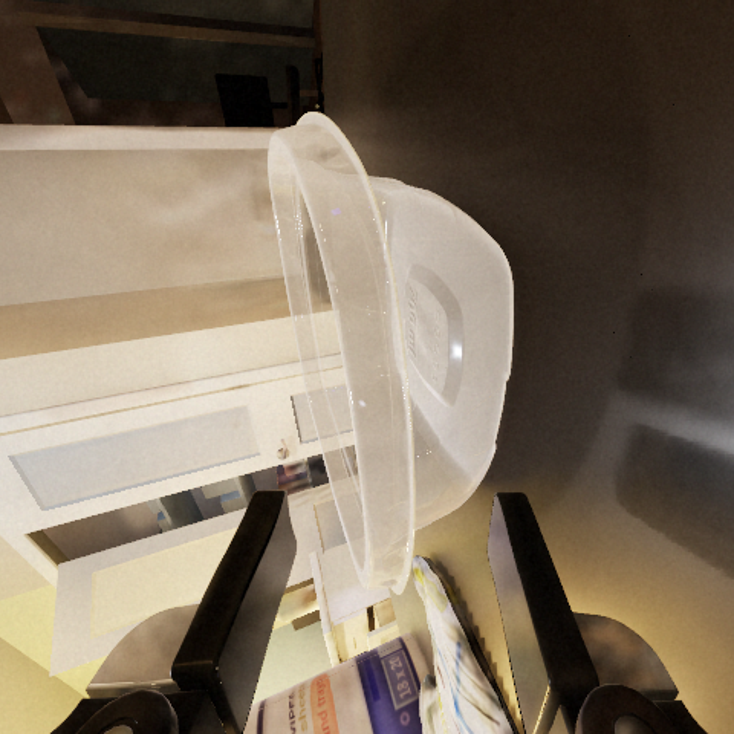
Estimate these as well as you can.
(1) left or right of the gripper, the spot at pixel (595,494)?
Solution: right
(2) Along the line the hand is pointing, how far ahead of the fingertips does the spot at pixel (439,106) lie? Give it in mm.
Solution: 90 mm
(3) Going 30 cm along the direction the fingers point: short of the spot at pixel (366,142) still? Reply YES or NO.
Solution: NO
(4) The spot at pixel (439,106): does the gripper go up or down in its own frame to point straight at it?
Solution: up
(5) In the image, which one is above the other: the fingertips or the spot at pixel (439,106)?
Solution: the spot at pixel (439,106)
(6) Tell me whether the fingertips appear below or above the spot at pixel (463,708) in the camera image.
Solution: above
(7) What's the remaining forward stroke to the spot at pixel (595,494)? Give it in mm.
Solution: 6 mm
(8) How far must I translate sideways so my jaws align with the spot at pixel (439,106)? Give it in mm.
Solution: right 16 mm
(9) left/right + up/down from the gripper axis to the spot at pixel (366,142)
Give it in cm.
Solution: left 2 cm / up 10 cm
